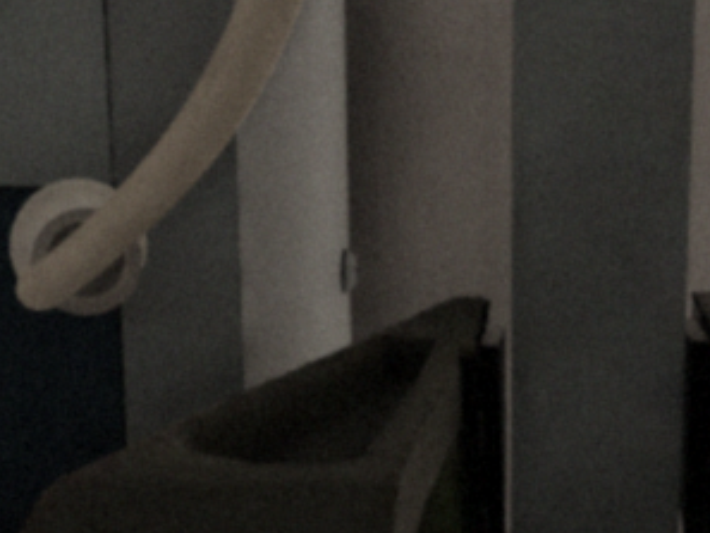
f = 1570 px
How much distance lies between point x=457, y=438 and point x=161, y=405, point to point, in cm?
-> 2.5 cm.
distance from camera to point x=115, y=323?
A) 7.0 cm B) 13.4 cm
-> B) 13.4 cm
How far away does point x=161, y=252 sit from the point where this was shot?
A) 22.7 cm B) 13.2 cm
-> B) 13.2 cm
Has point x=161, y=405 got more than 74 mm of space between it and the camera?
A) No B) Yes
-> B) Yes
